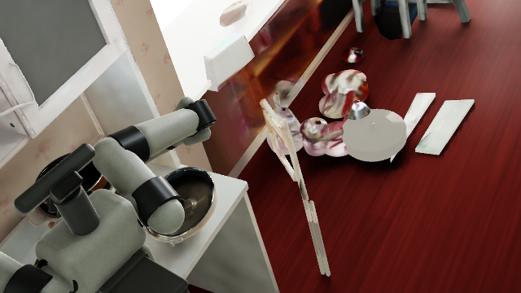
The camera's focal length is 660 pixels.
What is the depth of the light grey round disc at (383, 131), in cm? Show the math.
True span ≈ 31.2 cm
Opposite edges: (346, 146), (405, 123)
Span in pixels = √((405 − 346)² + (146 − 123)²) = 63 px
Depth = focal length × true span ÷ span in pixels = 660 × 31.2 ÷ 63 = 326.9 cm
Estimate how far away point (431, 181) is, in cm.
300.5
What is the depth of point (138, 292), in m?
1.297
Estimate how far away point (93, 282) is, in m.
1.304
